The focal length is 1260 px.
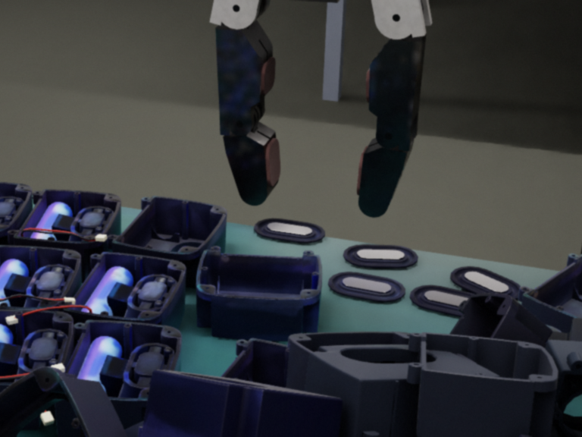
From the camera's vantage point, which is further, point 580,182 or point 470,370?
point 580,182

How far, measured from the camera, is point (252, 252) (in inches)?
34.13

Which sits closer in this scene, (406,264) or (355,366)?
(355,366)

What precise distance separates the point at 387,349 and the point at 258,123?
0.327 meters

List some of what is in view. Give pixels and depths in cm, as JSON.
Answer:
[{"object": "dark blue housing", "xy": [289, 300], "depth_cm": 75.1}, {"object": "black housing", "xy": [1, 411], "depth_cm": 57.6}]

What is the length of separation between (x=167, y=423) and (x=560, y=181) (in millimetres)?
2348

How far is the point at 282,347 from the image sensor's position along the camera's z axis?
704 millimetres

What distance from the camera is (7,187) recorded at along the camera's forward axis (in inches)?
34.69

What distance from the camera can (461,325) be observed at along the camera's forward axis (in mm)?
666

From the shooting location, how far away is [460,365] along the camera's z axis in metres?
0.575

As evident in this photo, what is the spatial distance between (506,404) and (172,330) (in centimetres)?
24.6

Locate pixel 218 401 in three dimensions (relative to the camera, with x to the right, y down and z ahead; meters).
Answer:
(-0.029, 0.074, 0.509)

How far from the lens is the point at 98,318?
72.5 centimetres

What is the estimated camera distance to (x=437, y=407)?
529 mm

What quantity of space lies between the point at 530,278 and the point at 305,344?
30.0 centimetres

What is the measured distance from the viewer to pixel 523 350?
58.6 cm

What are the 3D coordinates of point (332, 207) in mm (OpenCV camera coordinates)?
(86, -23, 2624)

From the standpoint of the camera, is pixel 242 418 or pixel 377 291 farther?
pixel 377 291
